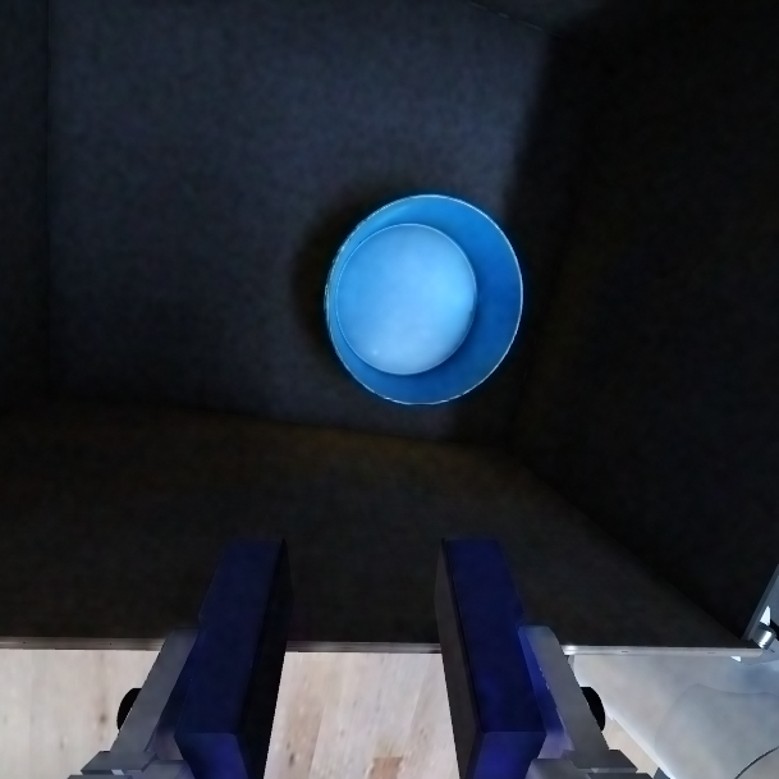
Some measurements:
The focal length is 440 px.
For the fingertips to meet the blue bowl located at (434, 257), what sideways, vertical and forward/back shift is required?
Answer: right 4.3 cm, up 2.2 cm, forward 22.9 cm
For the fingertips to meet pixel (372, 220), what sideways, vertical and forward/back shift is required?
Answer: right 0.3 cm, up 4.9 cm, forward 19.0 cm
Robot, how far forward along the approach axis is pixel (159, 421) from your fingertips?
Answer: 16.1 cm
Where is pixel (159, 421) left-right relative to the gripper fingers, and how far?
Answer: left 12.6 cm
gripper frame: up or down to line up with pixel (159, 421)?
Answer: down
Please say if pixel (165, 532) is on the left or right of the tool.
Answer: left
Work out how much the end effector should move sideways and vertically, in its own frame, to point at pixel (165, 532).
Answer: left 7.4 cm, down 4.3 cm
